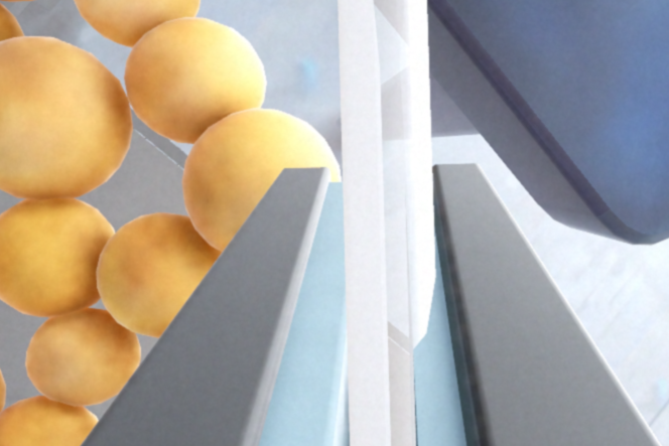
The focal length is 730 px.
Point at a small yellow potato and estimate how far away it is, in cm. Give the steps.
Pixel: (55, 131)
Edges: (4, 191), (76, 47)
Apparent size = √((76 - 4)² + (191 - 47)²) = 161 px
True size ≈ 2.4 cm
Distance from the camera = focal length · true size / apparent size = 730 · 2.4 / 161 = 10.9 cm
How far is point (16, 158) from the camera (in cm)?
10.5
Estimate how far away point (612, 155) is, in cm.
27.0
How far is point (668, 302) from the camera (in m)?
1.10
